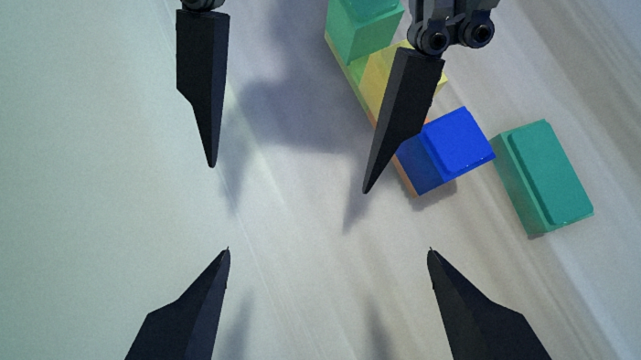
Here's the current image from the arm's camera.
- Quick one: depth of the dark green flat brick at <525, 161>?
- 210 mm.
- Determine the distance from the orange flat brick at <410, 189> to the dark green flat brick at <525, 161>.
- 67 mm.
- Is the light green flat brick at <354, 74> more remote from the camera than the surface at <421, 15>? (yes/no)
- Yes.
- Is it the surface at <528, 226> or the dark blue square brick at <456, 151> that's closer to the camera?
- The dark blue square brick at <456, 151>.
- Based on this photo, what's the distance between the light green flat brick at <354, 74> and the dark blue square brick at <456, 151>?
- 89 mm.
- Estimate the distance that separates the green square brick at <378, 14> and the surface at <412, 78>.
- 94 mm.
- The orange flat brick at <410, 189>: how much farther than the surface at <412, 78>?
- 102 mm.
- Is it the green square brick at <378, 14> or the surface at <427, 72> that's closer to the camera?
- The surface at <427, 72>.
